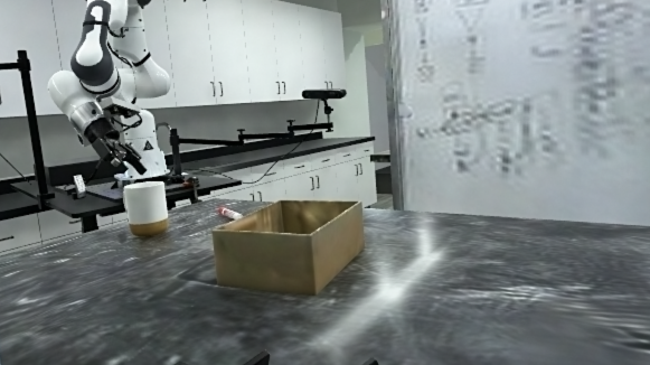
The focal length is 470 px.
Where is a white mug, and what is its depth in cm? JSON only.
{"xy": [149, 198], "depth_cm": 105.1}
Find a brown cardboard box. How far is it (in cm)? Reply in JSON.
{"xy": [312, 250], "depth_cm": 63.9}
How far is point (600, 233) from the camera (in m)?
0.810
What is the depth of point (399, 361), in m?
0.465
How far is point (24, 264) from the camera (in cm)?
92.4
